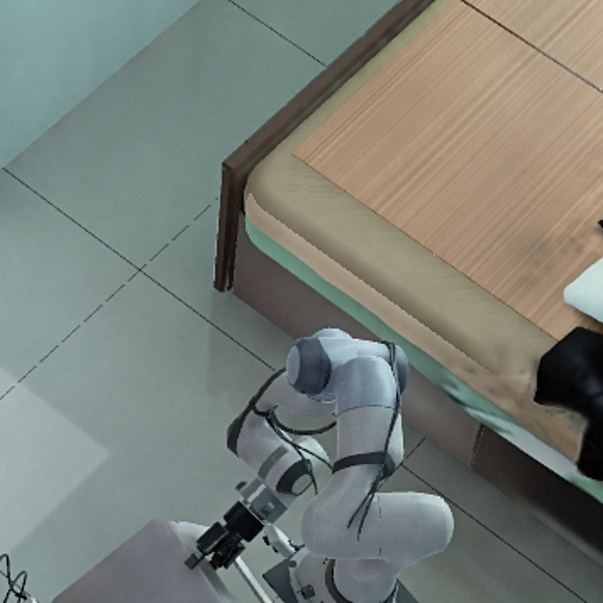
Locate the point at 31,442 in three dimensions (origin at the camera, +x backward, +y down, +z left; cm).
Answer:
(-467.4, 32.2, 61.6)

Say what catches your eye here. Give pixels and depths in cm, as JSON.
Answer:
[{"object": "black garment", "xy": [581, 381], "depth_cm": 425.5}]

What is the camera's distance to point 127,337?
484.7 cm

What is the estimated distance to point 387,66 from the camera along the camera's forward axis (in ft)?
15.488

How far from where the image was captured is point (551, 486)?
4531mm

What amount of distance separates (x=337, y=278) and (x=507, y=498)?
67.3cm

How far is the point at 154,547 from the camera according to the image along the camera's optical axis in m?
4.000

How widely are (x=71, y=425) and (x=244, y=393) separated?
409mm

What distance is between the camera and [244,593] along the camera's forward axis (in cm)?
450.9

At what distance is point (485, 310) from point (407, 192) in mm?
340

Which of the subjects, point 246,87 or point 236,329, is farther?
point 246,87

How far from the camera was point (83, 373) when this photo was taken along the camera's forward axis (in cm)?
478.5

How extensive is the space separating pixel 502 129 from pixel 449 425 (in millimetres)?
680

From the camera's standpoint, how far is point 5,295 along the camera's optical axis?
192.36 inches

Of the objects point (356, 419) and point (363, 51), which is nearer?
point (356, 419)

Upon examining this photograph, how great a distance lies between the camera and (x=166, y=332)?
4.863 meters

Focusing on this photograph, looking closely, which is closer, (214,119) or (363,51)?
(363,51)

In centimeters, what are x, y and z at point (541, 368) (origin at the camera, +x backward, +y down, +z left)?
(-429.5, 14.0, -50.1)
